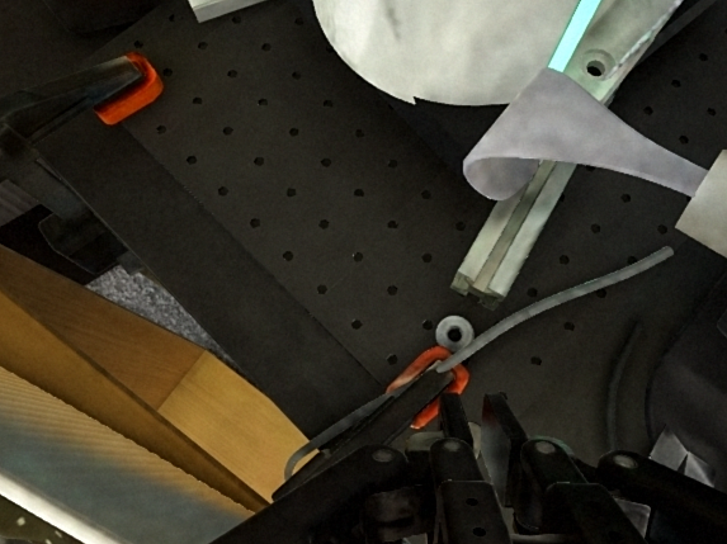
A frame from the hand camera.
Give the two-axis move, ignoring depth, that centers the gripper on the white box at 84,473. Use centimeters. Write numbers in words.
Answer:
fifteen centimetres to the left, three centimetres down
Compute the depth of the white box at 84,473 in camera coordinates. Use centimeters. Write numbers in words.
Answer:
nineteen centimetres
